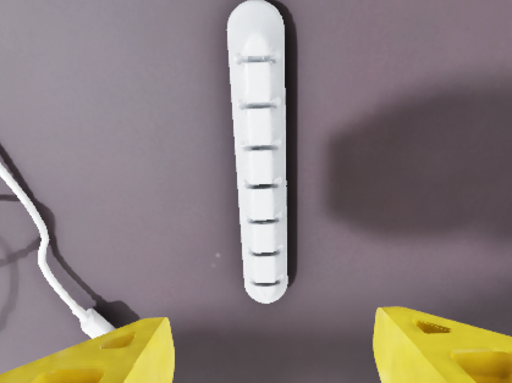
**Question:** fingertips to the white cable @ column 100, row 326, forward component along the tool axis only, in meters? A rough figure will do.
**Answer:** Close to 0.07 metres.

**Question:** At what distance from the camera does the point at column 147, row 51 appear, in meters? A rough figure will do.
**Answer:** Depth: 0.14 metres.

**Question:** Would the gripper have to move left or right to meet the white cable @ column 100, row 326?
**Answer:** It's left for the white cable @ column 100, row 326.

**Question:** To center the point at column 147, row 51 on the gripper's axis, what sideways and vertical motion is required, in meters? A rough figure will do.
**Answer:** Move the gripper 0.04 metres left and 0.05 metres up.

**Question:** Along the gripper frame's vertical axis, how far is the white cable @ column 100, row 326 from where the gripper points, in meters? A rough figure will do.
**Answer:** It's 0.07 metres down.

